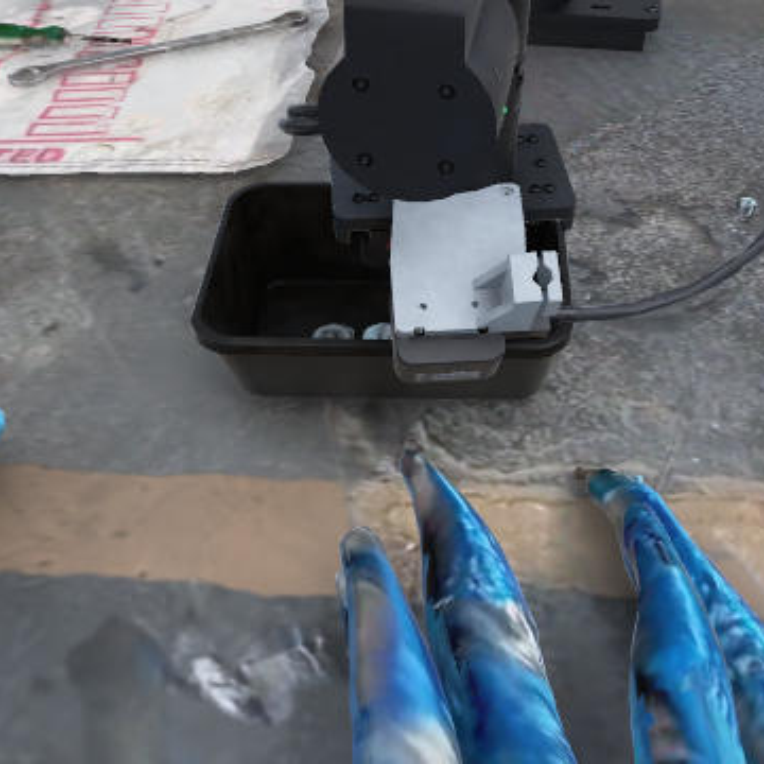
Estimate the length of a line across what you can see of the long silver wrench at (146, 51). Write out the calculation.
Real size ~ 22.8 cm
Endpoints: (8, 81), (309, 17)
Size in the image = sqrt((309 - 8)**2 + (81 - 17)**2) = 308 px
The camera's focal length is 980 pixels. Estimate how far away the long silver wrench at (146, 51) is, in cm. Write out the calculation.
Depth = focal length * real size / size in the image = 980 * 22.8 / 308 = 72.5 cm
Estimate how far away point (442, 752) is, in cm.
28.5
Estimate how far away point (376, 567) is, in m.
0.322
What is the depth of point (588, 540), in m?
0.427
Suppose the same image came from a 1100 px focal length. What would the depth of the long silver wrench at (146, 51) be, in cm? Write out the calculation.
Depth = focal length * real size / size in the image = 1100 * 22.8 / 308 = 81.4 cm
